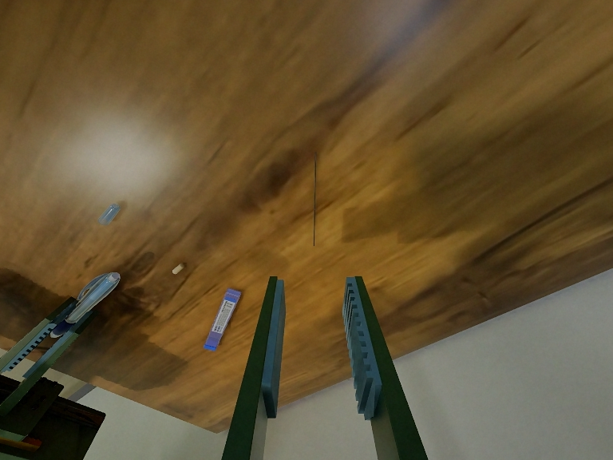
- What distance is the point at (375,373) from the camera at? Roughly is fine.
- 7 centimetres
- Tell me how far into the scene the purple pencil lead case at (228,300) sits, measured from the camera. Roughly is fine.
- 18 centimetres
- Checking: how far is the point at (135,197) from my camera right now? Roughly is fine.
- 14 centimetres
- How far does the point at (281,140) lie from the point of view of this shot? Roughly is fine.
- 12 centimetres
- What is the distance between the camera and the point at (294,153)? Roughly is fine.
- 13 centimetres
